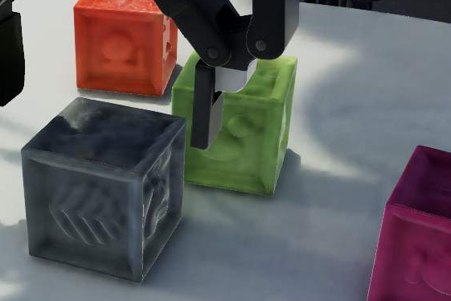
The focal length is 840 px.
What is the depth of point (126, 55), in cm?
49.7
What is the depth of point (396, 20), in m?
0.626
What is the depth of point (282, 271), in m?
0.370
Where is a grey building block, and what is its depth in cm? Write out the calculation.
Pixel: (120, 215)
Endpoints: (85, 269), (116, 103)
Apparent span = √((116 - 85)² + (269 - 103)²) = 169 px
Actual span ≈ 7.5 cm
Distance = focal length · actual span / apparent span = 840 · 7.5 / 169 = 37.3 cm
